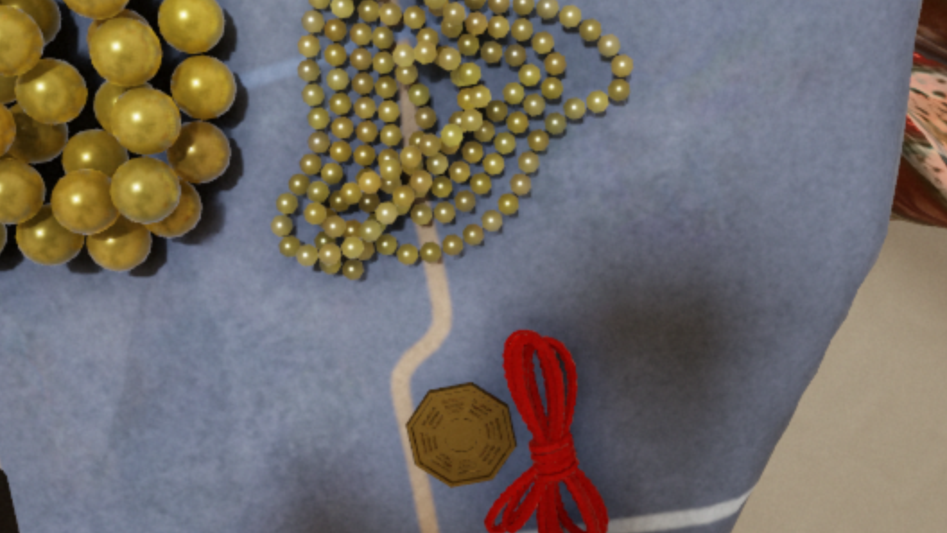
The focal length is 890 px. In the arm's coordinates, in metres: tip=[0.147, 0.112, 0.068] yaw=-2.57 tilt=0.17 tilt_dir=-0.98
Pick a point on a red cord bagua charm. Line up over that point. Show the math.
Red cord bagua charm: pixel (521, 347)
Where the gripper would land: (481, 277)
Offset right in the picture ≈ 0.007 m
Offset up in the picture ≈ -0.011 m
Picture right, in the arm's axes = (cos(yaw), sin(yaw)) = (cos(-2.57), sin(-2.57)) = (-0.841, -0.541)
Picture up, in the arm's axes = (-sin(yaw), cos(yaw)) = (0.541, -0.841)
Move = offset right * picture right + offset up * picture up = 0.007 * (-0.841, -0.541) + (-0.011) * (0.541, -0.841) = (-0.012, 0.005) m
New position = tip + move = (0.147, 0.112) + (-0.012, 0.005) = (0.135, 0.117) m
Distance to move = sqrt((-0.012)^2 + 0.005^2) = 0.013 m
Lined up to begin with (within 0.02 m)? 0.013 < 0.02, so yes
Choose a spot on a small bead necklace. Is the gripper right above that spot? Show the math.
Small bead necklace: pixel (418, 140)
Where the gripper would land: (481, 277)
Offset right in the picture ≈ -0.011 m
Offset up in the picture ≈ 0.027 m
Picture right, in the arm's axes = (cos(yaw), sin(yaw)) = (cos(-2.57), sin(-2.57)) = (-0.841, -0.541)
Picture up, in the arm's axes = (-sin(yaw), cos(yaw)) = (0.541, -0.841)
Move = offset right * picture right + offset up * picture up = -0.011 * (-0.841, -0.541) + 0.027 * (0.541, -0.841) = (0.024, -0.017) m
New position = tip + move = (0.147, 0.112) + (0.024, -0.017) = (0.171, 0.095) m
Distance to move = sqrt(0.024^2 + (-0.017)^2) = 0.029 m
Lined up (within 0.02 m)? 0.029 >= 0.02, so no
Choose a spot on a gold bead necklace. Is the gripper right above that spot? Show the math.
Gold bead necklace: pixel (83, 201)
Where the gripper would land: (481, 277)
Offset right in the picture ≈ -0.065 m
Offset up in the picture ≈ 0.018 m
Picture right, in the arm's axes = (cos(yaw), sin(yaw)) = (cos(-2.57), sin(-2.57)) = (-0.841, -0.541)
Picture up, in the arm's axes = (-sin(yaw), cos(yaw)) = (0.541, -0.841)
Move = offset right * picture right + offset up * picture up = -0.065 * (-0.841, -0.541) + 0.018 * (0.541, -0.841) = (0.064, 0.020) m
New position = tip + move = (0.147, 0.112) + (0.064, 0.020) = (0.211, 0.132) m
Distance to move = sqrt(0.064^2 + 0.020^2) = 0.067 m
Lined up (within 0.02 m)? 0.067 >= 0.02, so no
